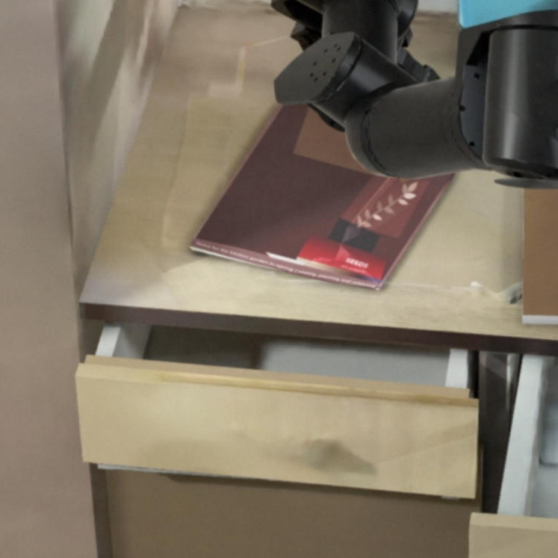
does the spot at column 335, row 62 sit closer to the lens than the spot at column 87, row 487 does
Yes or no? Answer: Yes.
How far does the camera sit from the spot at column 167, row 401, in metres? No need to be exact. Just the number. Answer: 3.0
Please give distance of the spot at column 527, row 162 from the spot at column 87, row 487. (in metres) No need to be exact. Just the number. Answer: 0.9
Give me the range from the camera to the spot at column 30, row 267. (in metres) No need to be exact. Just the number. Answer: 3.0
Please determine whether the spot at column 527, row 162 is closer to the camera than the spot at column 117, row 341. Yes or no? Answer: Yes.
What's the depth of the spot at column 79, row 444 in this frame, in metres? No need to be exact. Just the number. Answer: 3.2
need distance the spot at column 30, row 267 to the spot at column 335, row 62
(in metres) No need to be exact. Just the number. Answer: 0.5
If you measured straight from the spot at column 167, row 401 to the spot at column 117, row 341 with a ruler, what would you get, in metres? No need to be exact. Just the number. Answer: 0.1
